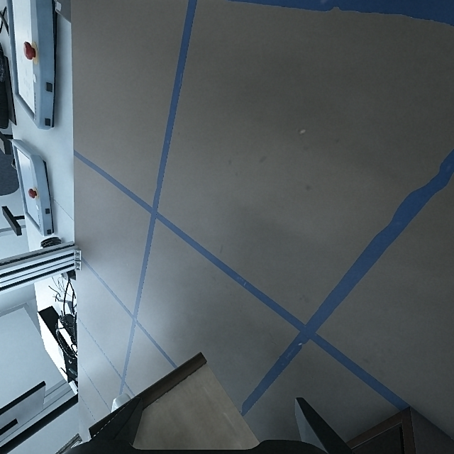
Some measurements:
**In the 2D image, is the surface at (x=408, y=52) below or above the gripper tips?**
above

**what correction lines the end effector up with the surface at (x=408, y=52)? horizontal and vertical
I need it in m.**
right 0.113 m / up 0.204 m

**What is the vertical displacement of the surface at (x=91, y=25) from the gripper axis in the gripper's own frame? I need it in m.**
up 0.355 m

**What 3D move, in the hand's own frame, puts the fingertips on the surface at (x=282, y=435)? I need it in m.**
right 0.073 m / down 0.163 m / forward 0.128 m

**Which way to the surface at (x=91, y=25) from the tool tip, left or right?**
left

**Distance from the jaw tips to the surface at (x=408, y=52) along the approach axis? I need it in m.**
0.021 m

